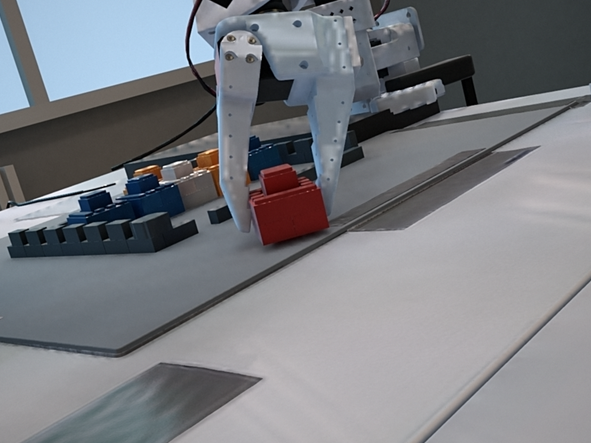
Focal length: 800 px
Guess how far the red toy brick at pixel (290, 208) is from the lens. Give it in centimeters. Depth: 36.4 centimeters.
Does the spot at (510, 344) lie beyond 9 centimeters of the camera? yes
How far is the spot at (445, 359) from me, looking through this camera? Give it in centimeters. The spot at (445, 359) sits about 20.8 centimeters away.
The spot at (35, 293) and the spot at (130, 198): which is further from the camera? I'd go with the spot at (130, 198).
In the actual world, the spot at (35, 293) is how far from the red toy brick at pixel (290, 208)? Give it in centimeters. Around 14.6 centimeters, point to point.
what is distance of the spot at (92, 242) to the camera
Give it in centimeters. It's 47.2 centimeters away.
